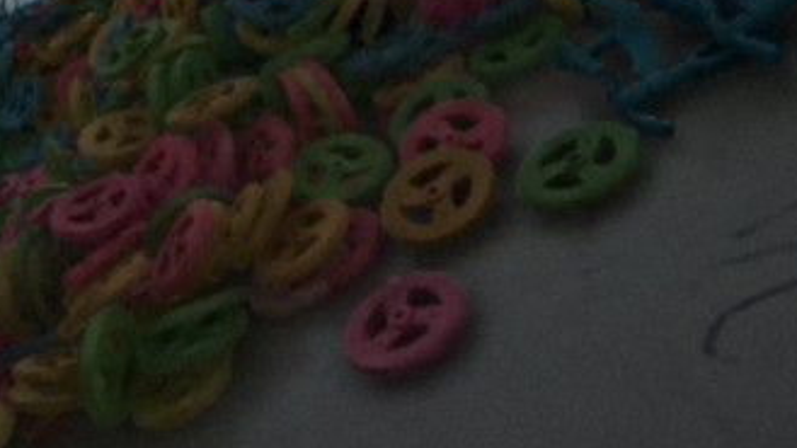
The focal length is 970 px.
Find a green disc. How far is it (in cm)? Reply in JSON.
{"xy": [539, 199], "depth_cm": 22.4}
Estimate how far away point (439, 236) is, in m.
0.234
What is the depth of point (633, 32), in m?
0.251
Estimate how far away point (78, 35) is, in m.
0.476
